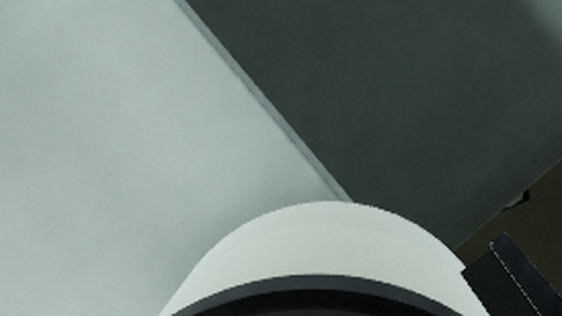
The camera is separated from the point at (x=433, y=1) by 56.3 cm.
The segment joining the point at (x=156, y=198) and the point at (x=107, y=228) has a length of 1.6 cm.
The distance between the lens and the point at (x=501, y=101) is 56.5 cm.
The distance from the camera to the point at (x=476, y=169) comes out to 56.9 cm.
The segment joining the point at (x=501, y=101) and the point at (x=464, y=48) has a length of 3.2 cm.
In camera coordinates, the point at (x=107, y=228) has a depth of 31.9 cm.
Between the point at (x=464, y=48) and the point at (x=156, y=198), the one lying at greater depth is the point at (x=464, y=48).
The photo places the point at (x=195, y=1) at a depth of 56.9 cm.
